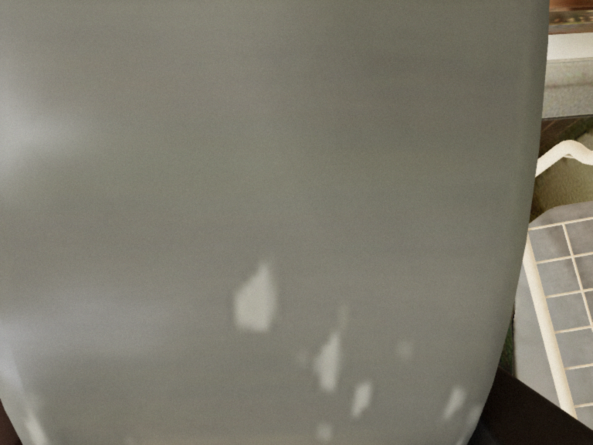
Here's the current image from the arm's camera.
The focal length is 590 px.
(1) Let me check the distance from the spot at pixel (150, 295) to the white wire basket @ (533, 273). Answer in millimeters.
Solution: Close to 612mm.
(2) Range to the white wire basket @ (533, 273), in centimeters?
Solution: Its depth is about 60.5cm.
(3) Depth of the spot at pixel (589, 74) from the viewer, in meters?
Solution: 1.268m.
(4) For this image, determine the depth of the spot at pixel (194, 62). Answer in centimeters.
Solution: The depth is 4.4cm.
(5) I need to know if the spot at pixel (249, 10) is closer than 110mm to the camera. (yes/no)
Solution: Yes
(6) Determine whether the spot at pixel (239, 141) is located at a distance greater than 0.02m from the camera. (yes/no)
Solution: Yes
